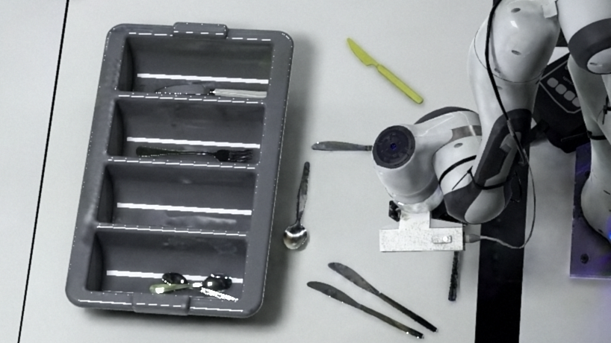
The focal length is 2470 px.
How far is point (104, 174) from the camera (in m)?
4.107
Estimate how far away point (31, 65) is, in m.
4.333
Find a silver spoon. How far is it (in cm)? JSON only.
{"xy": [212, 284], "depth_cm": 407.3}
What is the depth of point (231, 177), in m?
4.098
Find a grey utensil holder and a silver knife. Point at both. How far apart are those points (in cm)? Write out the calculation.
Grey utensil holder: pixel (192, 227), depth: about 414.1 cm
Silver knife: pixel (358, 278), depth: about 406.7 cm
Gap in the image plane: about 28.7 cm
Depth gap = 414.1 - 406.7 = 7.4 cm
Distance = sqrt(gap in the image plane^2 + depth gap^2) = sqrt(28.7^2 + 7.4^2) = 29.6 cm
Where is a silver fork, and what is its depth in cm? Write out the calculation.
Position in the image: (222, 156)
Opposite edges: (136, 152), (252, 156)
Size in the image = sqrt((252 - 136)^2 + (156 - 152)^2) = 116 px
True size: about 20.3 cm
Distance = focal length * true size / size in the image = 2470 * 20.3 / 116 = 432.2 cm
